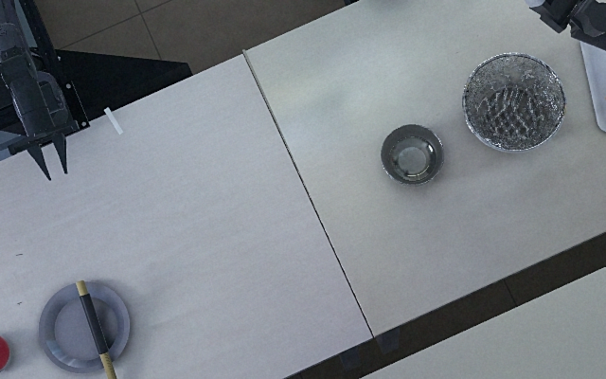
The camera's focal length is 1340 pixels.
Q: Is the large silver container's width under 0.56 ft? (yes/no)
A: no
Q: Is the grey bowl's width under 0.19 ft? (yes/no)
A: no
